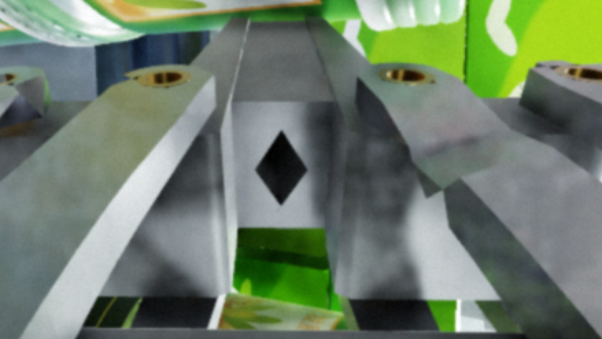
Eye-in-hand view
### For the log: distance between the spot at (594, 229) and the spot at (255, 271)? In millimetres, please.
310 millimetres

### What's the camera depth reading for the spot at (255, 271)? In millimetres, please.
321 millimetres

### How far does the spot at (284, 236) sit from the spot at (288, 56)? In millimetres, please.
244 millimetres

### Does the spot at (288, 56) appear closer to the camera than the spot at (284, 236) in this picture? True or false?
true

### Which lies at the greater depth: the spot at (244, 305) or the spot at (381, 54)?
the spot at (381, 54)

### Out of the spot at (594, 229) and the spot at (136, 298), which one is the farther away?
the spot at (136, 298)

### Distance between the spot at (381, 54) and the spot at (244, 305) please
In millimetres, please.
172 millimetres

